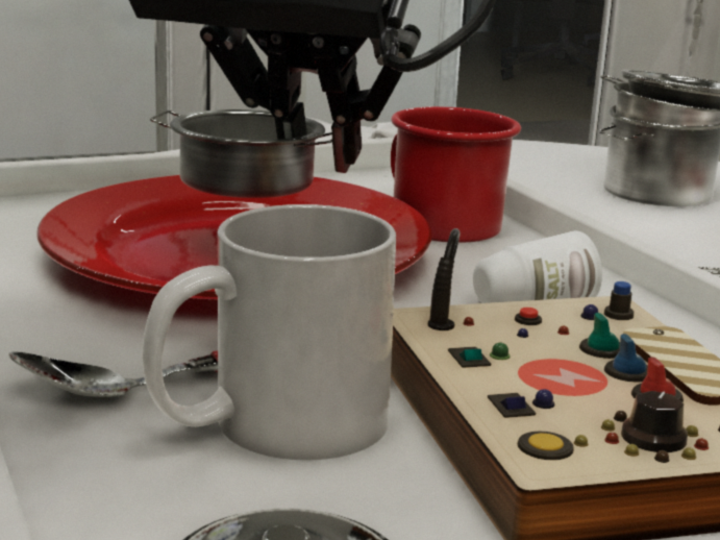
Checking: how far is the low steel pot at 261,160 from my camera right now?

Approximately 72.9cm.

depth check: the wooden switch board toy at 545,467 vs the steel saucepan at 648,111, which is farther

Farther: the steel saucepan

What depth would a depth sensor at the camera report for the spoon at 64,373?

The depth is 59.1cm.

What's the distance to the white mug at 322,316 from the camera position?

That's 50.8cm.

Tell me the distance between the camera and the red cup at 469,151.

Somewhere near 81.5cm.

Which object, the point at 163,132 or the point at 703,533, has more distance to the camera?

I think the point at 163,132.

